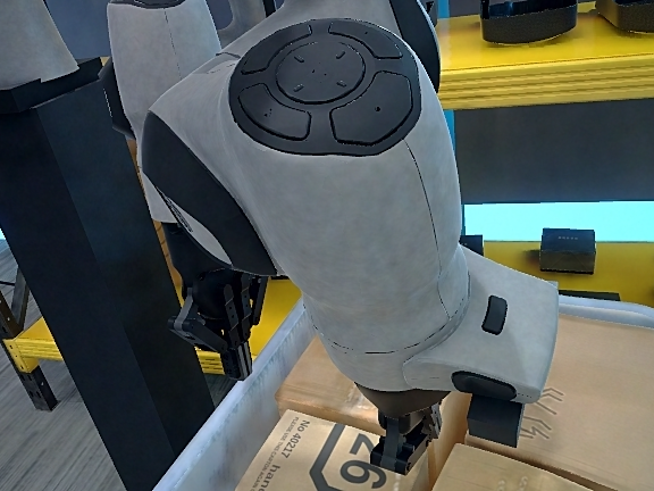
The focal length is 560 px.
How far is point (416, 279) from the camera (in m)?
0.229
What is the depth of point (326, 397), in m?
0.561
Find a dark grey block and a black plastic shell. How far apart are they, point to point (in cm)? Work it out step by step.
Dark grey block: pixel (556, 255), depth ≈ 122.0 cm
Black plastic shell: pixel (551, 17), depth ≈ 78.3 cm
Offset across the image ≈ 38.7 cm
Depth offset = 122.0 - 78.3 = 43.7 cm
Straight-line distance = √(offset across the image² + depth offset²) = √(38.7² + 43.7²) = 58.4 cm
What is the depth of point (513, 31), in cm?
80.2
